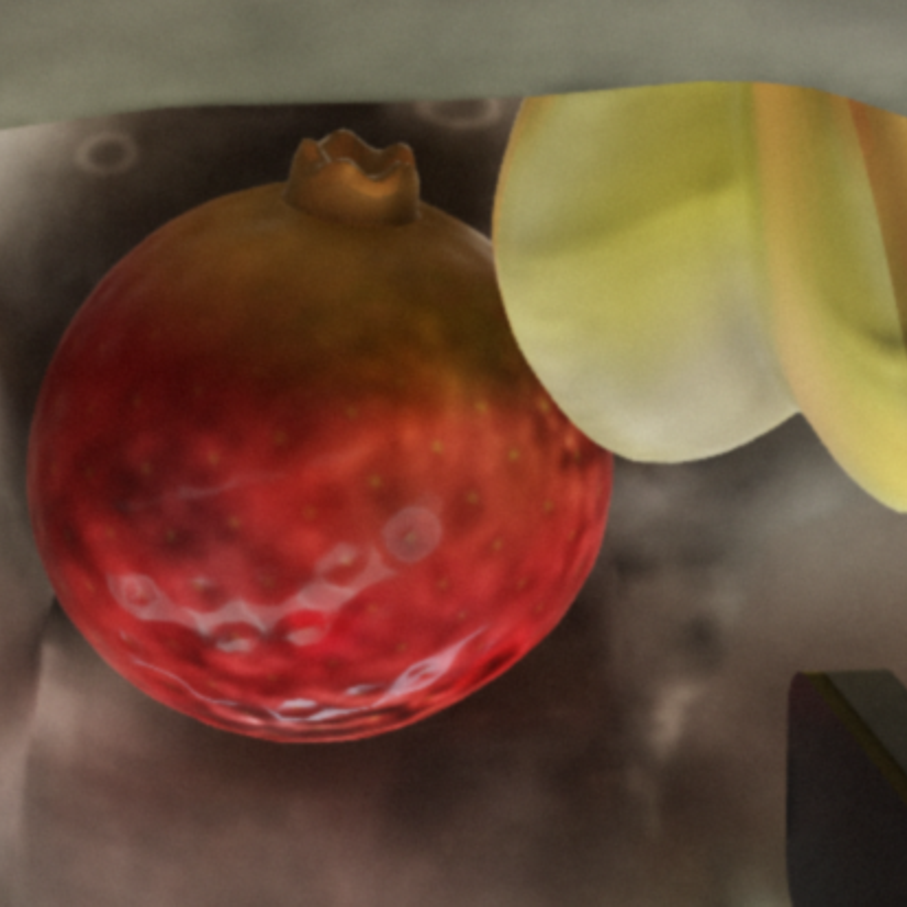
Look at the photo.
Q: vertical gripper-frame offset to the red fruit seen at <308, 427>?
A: That's 0.017 m up, gripper frame.
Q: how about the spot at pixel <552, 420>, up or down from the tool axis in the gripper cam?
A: Camera frame says up.
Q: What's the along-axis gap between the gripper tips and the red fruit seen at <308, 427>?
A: Approx. 0.055 m.
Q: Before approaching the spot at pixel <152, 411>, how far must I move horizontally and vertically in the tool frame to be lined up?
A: It's 0.015 m left and 0.018 m up in the gripper's frame.
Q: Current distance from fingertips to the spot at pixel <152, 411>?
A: About 0.065 m straight-line.
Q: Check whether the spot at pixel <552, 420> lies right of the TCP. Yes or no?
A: yes
